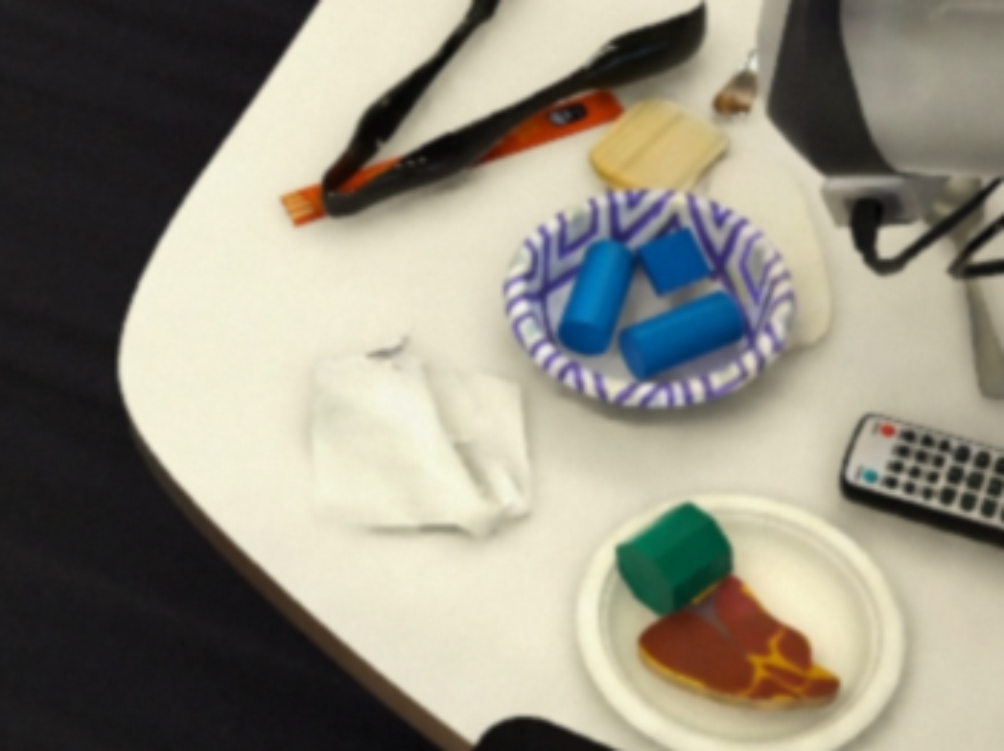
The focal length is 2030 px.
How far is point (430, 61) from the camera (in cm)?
122.9
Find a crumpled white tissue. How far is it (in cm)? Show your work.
Location: (424, 441)
Edges: (313, 438), (523, 430)
Size in pixels = √((523 - 313)² + (438 - 430)²) = 210 px
Real size ≈ 11.1 cm
Depth = focal length · real size / size in pixels = 2030 · 11.1 / 210 = 107.3 cm
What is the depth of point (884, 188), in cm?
79.7
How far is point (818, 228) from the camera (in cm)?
114.8
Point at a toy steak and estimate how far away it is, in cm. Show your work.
Location: (729, 645)
Edges: (676, 610), (792, 710)
Size in pixels = √((792 - 676)² + (710 - 610)²) = 153 px
Real size ≈ 7.2 cm
Depth = focal length · real size / size in pixels = 2030 · 7.2 / 153 = 95.5 cm
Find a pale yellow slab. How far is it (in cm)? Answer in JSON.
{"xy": [660, 136], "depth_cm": 119.7}
